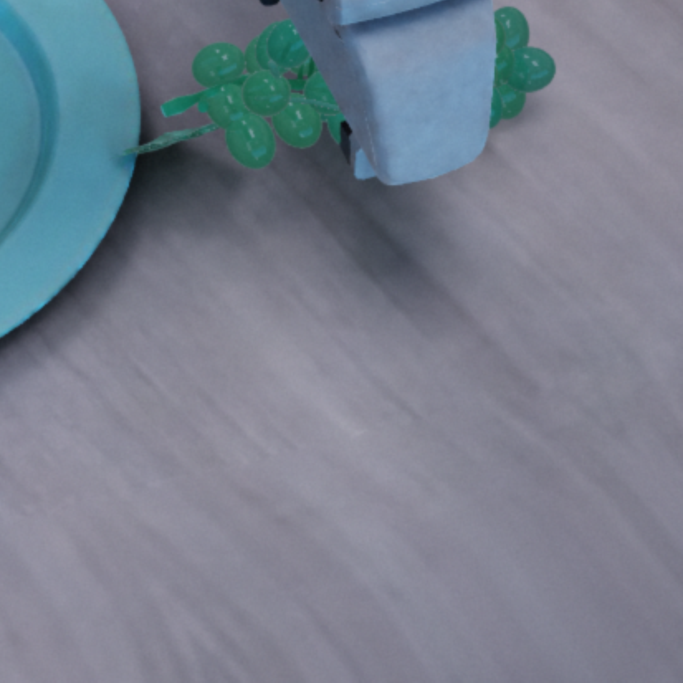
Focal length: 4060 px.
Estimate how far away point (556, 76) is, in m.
1.51
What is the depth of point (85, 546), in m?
1.40
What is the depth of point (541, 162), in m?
1.49
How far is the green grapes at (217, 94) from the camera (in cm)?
147.6
